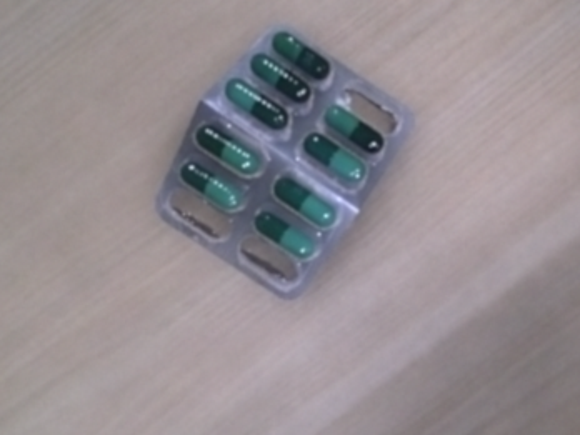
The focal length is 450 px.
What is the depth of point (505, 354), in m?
0.156
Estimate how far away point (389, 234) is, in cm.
15.3
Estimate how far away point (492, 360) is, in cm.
15.6
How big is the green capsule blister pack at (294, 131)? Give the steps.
Physical size: about 7.6 cm
Edges: (213, 254), (341, 62)
Size in pixels = sqrt((341 - 213)^2 + (254 - 62)^2) = 231 px
